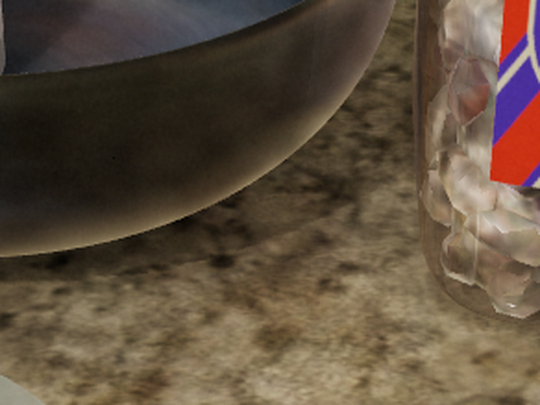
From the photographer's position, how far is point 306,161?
640mm

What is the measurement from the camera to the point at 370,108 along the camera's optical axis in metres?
0.660

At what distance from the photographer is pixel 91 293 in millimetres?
594

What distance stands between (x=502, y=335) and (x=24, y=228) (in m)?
0.103

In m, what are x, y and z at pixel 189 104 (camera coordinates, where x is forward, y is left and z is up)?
(0.549, 0.016, 0.019)

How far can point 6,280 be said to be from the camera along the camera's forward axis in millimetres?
598

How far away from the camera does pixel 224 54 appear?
54.8 cm

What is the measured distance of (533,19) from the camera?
540mm

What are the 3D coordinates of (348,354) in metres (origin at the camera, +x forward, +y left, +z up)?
(0.579, -0.016, -0.031)

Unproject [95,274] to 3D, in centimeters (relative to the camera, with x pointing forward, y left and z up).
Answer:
(60.0, 3.7, -1.5)

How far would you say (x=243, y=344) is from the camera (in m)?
0.580

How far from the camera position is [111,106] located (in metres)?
0.541

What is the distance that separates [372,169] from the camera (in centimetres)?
63.8
